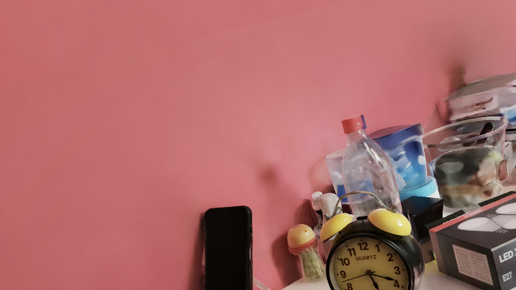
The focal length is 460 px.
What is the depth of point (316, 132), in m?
0.80
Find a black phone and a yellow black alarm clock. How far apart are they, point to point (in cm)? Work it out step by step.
Black phone: at (227, 242), depth ≈ 65.5 cm
Yellow black alarm clock: at (370, 248), depth ≈ 54.5 cm
Offset in the image plane ≈ 17.2 cm
Depth offset = 65.5 − 54.5 = 11.0 cm
Straight-line distance = √(offset in the image plane² + depth offset²) = √(17.2² + 11.0²) = 20.4 cm
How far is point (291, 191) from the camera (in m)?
0.78
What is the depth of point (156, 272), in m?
0.66
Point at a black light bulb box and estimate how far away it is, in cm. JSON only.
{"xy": [498, 246], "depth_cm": 53.1}
